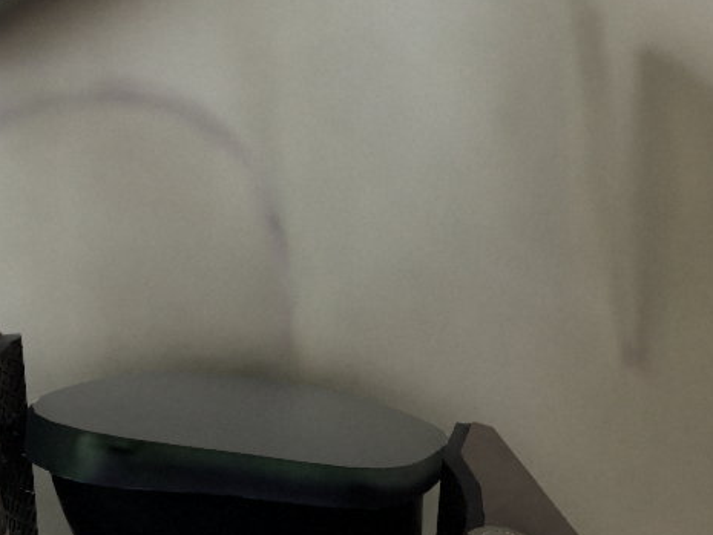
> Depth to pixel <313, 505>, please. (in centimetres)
~16.9 cm
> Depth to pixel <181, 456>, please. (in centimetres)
~16.6 cm
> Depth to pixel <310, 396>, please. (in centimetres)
~21.4 cm
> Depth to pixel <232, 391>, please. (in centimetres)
~20.8 cm
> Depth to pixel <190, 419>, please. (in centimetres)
~18.3 cm
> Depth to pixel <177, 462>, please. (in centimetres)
~16.6 cm
